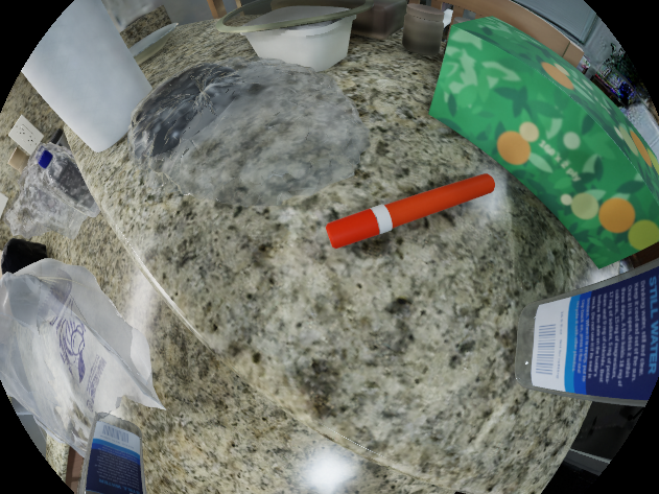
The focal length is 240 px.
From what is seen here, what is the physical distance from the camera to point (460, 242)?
150 mm

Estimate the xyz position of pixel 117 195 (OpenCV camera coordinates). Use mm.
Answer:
(-233, -56, 193)

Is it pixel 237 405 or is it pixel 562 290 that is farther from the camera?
pixel 237 405

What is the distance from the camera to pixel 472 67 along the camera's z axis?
12.1cm

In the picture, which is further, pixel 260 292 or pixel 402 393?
pixel 260 292

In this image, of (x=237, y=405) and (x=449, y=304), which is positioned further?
(x=237, y=405)

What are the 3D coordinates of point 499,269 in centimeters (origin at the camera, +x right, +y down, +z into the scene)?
(11.8, 1.6, 14.1)

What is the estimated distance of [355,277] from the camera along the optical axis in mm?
148

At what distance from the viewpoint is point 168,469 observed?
18.5 centimetres

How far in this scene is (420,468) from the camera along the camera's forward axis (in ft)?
0.334

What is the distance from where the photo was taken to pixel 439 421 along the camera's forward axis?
11.3 centimetres

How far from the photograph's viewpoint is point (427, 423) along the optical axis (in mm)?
113

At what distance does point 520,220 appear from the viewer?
15.1 centimetres

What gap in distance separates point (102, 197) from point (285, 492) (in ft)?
1.342

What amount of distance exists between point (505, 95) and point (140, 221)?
317 mm

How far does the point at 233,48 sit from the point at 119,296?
17.00 inches

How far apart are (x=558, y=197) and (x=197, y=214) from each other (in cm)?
29.4
